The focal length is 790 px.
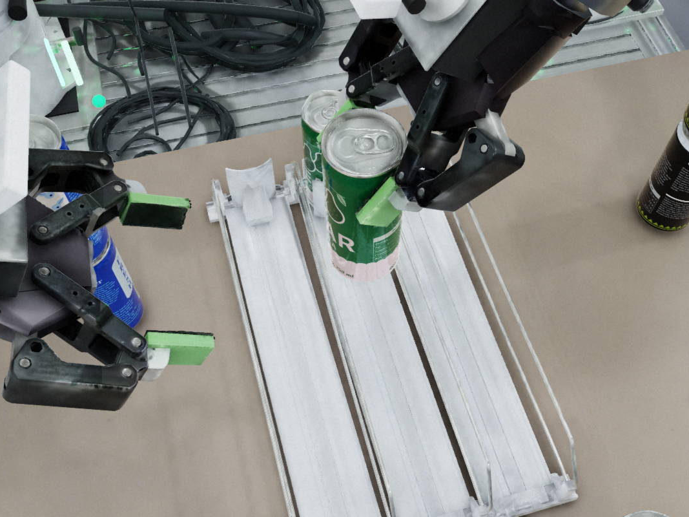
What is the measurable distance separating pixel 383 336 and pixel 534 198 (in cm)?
23.1

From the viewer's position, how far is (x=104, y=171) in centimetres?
45.5

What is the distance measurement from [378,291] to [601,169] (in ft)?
0.945

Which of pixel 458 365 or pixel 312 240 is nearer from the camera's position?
pixel 458 365

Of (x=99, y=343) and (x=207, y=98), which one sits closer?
(x=99, y=343)

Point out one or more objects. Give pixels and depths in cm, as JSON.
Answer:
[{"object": "white can rack", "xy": [430, 275], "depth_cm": 77.9}]

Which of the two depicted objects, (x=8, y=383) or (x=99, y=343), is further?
(x=99, y=343)

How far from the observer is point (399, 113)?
0.896m

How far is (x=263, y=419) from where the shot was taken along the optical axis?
0.716 metres

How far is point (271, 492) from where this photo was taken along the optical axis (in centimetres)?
68.3

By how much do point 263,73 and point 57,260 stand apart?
0.752 metres

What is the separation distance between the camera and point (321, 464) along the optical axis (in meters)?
0.685

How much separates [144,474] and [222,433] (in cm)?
7.5

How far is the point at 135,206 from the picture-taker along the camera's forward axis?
45.6cm

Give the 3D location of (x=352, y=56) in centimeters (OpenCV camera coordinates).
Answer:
(0.5, -12.3, 48.1)

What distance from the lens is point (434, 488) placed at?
0.674m

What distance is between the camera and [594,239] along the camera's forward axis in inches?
31.93

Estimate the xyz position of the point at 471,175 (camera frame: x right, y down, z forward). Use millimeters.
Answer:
(66, -43, 412)
